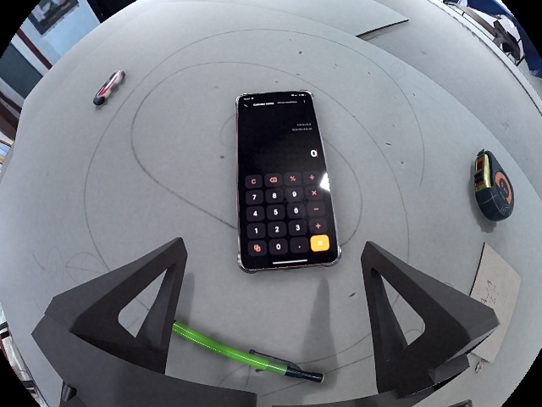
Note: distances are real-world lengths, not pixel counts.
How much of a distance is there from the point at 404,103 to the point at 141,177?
0.304 meters

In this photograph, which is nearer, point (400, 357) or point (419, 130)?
point (400, 357)

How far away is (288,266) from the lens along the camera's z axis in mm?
145

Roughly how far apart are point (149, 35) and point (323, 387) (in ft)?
1.904

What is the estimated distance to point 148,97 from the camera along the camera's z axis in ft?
0.702

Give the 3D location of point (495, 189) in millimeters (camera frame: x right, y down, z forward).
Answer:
(234, -15, 130)

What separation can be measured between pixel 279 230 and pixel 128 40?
498 millimetres

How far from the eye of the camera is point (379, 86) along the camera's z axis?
0.206 meters

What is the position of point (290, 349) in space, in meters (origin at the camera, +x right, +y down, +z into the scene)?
(0.015, 0.113, 0.136)

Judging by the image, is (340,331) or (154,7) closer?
(340,331)

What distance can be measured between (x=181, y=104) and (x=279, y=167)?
0.462ft

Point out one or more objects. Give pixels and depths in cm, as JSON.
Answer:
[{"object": "green pen", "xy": [226, 349], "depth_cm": 13.0}]

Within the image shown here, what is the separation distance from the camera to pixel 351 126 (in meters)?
0.188

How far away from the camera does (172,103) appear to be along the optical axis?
20.7 centimetres

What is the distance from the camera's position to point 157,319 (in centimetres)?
8.3

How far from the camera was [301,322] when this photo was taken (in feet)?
0.466

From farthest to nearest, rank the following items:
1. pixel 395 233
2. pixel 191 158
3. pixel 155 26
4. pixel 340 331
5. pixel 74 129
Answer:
pixel 155 26
pixel 74 129
pixel 191 158
pixel 395 233
pixel 340 331

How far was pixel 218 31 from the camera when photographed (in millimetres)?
252
